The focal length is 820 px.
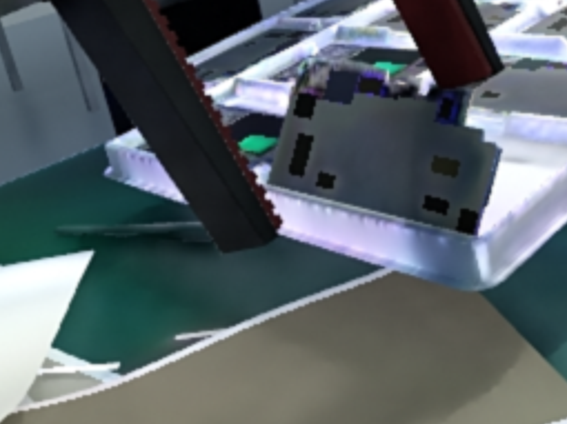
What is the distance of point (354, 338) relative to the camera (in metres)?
0.274

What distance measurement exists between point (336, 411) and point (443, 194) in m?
0.072

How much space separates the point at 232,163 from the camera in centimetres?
19.0

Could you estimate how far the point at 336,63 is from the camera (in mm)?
293

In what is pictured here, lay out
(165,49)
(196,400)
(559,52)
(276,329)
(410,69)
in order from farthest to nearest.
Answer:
1. (410,69)
2. (559,52)
3. (276,329)
4. (196,400)
5. (165,49)

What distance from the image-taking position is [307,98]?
0.301m

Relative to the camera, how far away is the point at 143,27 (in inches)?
7.20

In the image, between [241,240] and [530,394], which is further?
[530,394]

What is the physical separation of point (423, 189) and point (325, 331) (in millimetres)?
61

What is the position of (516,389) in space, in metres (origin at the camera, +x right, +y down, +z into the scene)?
(0.066, 0.050, 0.232)

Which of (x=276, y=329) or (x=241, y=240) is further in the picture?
(x=276, y=329)

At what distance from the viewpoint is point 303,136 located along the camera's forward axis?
0.300 meters

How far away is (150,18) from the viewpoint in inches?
7.24

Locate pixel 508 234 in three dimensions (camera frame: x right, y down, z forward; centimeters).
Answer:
(6.7, 0.7, 24.2)

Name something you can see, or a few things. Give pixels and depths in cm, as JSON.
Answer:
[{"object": "grey board", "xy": [327, 129], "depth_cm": 29.1}]

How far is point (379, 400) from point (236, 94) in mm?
226

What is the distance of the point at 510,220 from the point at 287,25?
0.357 metres

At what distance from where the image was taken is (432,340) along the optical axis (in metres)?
0.262
